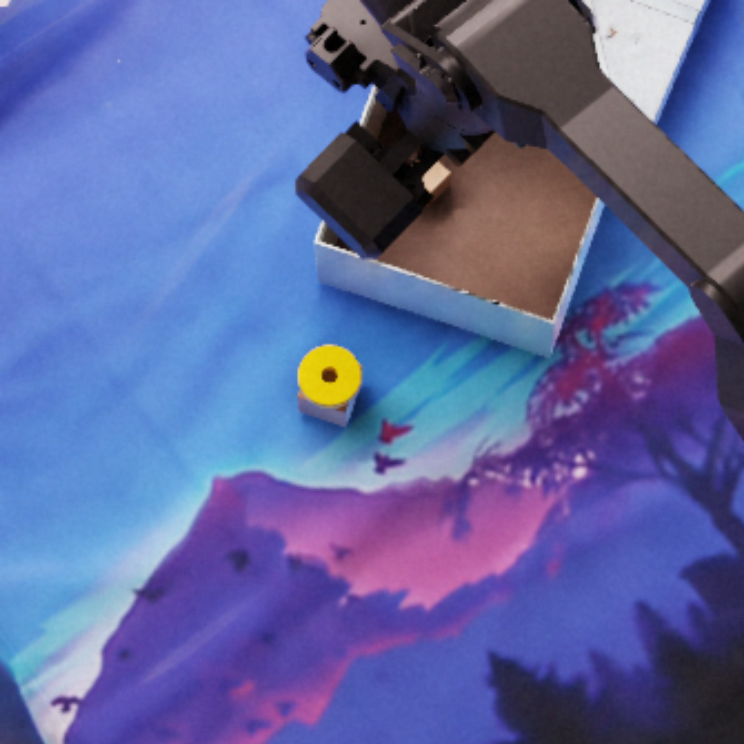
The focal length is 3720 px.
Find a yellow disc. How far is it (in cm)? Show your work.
Location: (307, 367)
Edges: (297, 376), (362, 376)
Size in the image = 362 - 297 = 65 px
True size ≈ 3.7 cm
Distance from the camera = focal length × true size / size in the image = 3720 × 3.7 / 65 = 211.8 cm
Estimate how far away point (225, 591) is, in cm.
212.8
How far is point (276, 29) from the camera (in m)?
2.224
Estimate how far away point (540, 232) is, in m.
2.195
